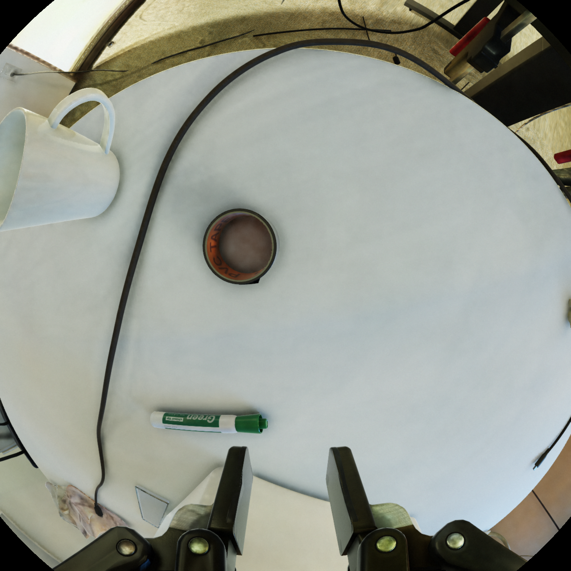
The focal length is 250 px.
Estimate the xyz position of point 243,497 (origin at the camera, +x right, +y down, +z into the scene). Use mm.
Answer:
(-14, 69, 61)

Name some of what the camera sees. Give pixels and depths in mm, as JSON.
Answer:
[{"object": "white cup", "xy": [55, 178], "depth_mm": 99}, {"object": "small black tape roll", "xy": [214, 255], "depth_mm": 169}, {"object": "black cable", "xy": [132, 270], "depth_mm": 180}, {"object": "green whiteboard marker", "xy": [208, 425], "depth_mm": 199}]

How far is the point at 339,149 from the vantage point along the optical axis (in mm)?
163

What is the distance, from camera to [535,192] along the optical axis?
15.3 cm

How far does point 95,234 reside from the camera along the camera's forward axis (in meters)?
0.184

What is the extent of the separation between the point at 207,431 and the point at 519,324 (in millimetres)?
332

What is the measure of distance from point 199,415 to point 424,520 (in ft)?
1.487

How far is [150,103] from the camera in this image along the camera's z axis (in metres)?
0.158

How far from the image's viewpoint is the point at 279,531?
0.545 feet

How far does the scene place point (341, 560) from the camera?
0.149 metres

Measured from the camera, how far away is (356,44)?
0.410ft

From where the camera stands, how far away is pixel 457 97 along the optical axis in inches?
5.63

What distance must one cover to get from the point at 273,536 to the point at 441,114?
410 mm

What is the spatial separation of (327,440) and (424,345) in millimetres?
131

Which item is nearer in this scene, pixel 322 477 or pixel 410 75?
pixel 410 75

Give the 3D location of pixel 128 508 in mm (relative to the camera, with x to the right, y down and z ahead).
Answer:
(-317, 451, 297)

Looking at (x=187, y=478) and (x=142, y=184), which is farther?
(x=187, y=478)

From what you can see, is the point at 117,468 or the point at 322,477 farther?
the point at 117,468
